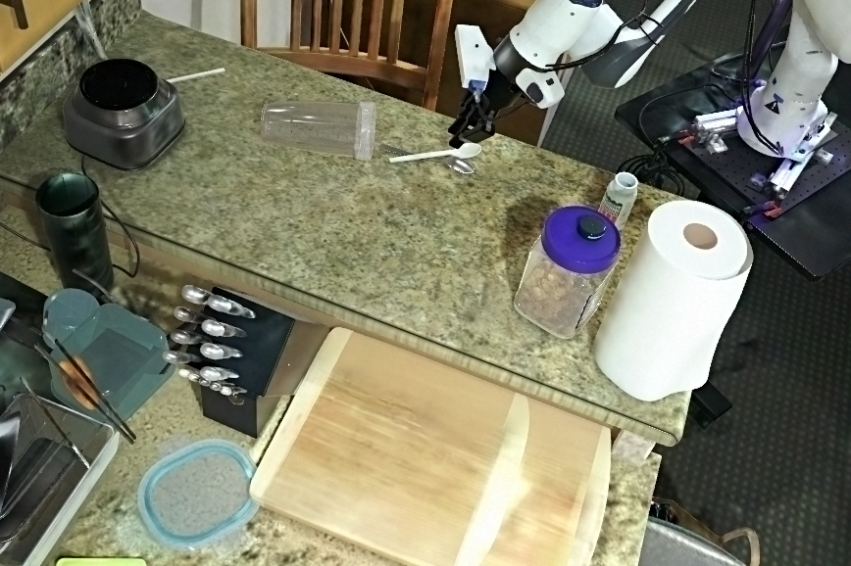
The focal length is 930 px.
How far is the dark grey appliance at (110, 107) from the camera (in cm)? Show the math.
True size ≈ 17.5 cm
Edge pixels: (78, 85), (168, 146)
Size in the image = sqrt((168 - 78)^2 + (146 - 85)^2) = 109 px
Depth = focal length * true size / size in the image = 930 * 17.5 / 109 = 149.3 cm
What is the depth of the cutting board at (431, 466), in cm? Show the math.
True size ≈ 49.2 cm
Edge pixels: (287, 411), (599, 532)
Size in the image = sqrt((599 - 287)^2 + (532 - 411)^2) = 335 px
Depth = focal length * true size / size in the image = 930 * 49.2 / 335 = 136.6 cm
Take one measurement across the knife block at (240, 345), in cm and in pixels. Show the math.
True size ≈ 20.4 cm
Edge pixels: (211, 419), (260, 298)
Size in the image = sqrt((260 - 211)^2 + (419 - 298)^2) = 131 px
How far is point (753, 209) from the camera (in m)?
1.947
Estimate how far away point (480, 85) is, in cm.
142.1
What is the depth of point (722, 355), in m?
2.680
